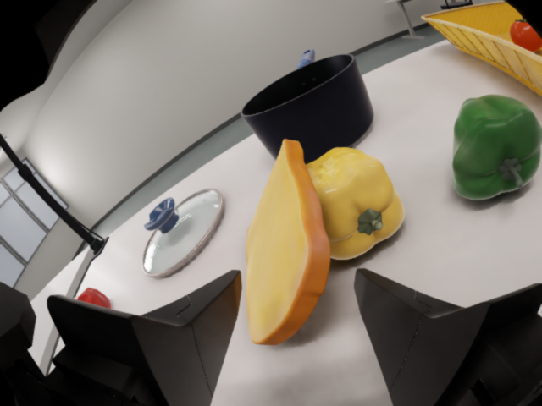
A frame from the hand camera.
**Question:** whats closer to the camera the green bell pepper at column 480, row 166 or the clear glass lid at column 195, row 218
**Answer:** The green bell pepper.

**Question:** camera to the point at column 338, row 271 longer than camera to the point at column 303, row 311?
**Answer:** yes

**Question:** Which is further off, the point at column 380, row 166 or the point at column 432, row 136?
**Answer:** The point at column 432, row 136 is more distant.

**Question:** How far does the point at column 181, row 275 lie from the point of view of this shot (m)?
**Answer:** It's 0.274 meters away.

